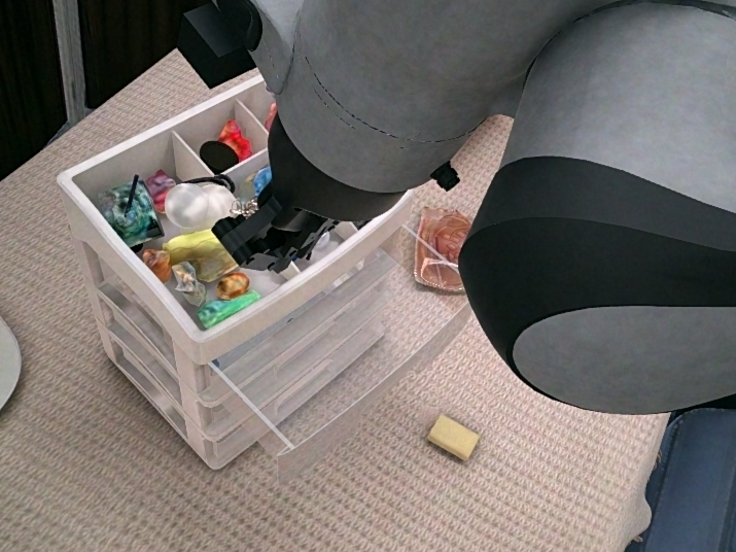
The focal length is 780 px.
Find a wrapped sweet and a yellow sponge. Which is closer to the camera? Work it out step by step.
Wrapped sweet: pixel (183, 275), depth: about 51.5 cm
Yellow sponge: pixel (444, 433), depth: about 70.8 cm
Depths: 51.5 < 70.8
Closer to the camera: wrapped sweet
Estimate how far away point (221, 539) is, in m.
0.635
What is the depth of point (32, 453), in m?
0.648
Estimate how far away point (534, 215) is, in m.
0.212
